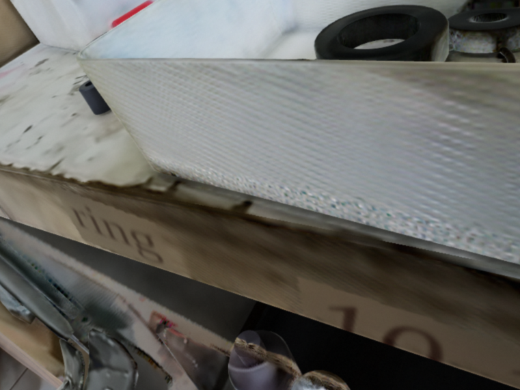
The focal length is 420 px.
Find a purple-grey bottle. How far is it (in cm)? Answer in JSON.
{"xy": [260, 359], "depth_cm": 33.1}
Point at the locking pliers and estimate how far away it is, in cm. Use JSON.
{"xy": [19, 283], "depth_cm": 27.7}
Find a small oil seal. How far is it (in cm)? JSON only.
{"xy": [492, 33], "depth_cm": 11.2}
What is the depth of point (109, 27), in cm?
24.9
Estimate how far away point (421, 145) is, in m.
0.06
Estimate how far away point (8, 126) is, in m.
0.20
